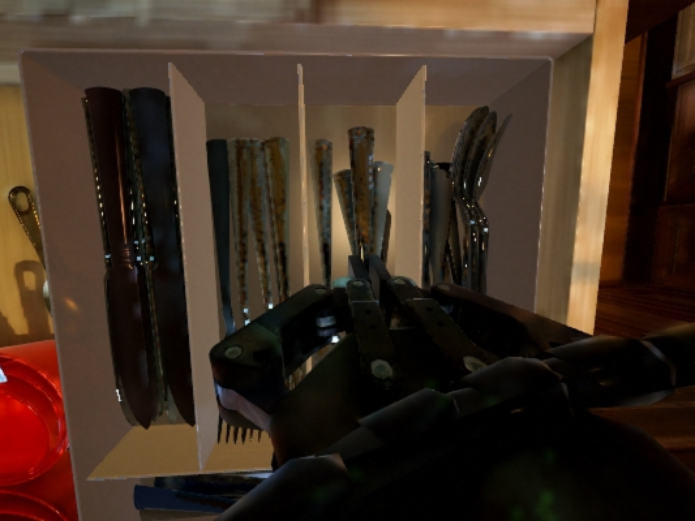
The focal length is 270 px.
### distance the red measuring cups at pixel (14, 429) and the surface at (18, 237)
13.2 cm

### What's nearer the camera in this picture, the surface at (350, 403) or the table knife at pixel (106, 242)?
The surface at (350, 403)

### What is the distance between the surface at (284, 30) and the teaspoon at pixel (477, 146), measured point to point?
14.3 cm

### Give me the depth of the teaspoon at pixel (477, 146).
19.9 cm

